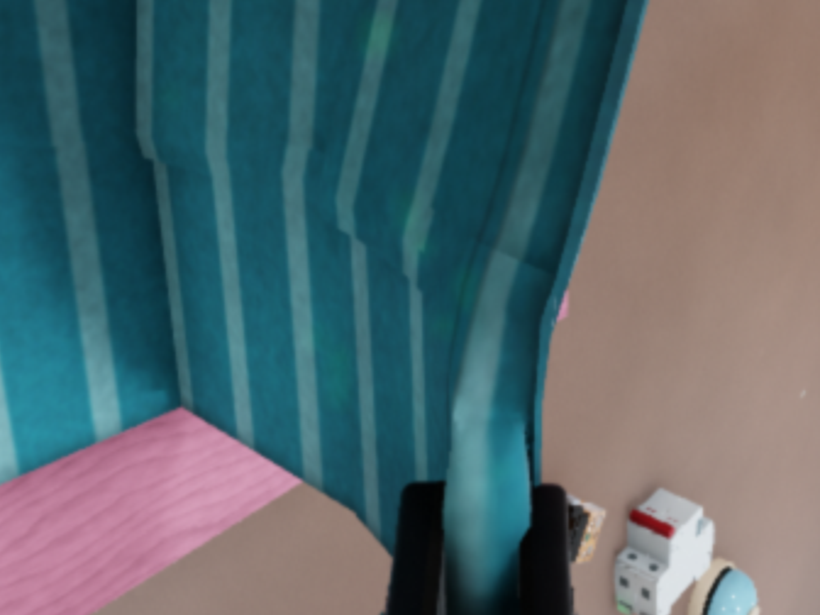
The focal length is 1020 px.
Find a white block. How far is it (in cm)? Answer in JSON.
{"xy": [667, 550], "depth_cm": 70.3}
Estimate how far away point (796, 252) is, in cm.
85.3
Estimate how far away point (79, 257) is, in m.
0.24
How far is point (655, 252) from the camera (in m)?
0.66
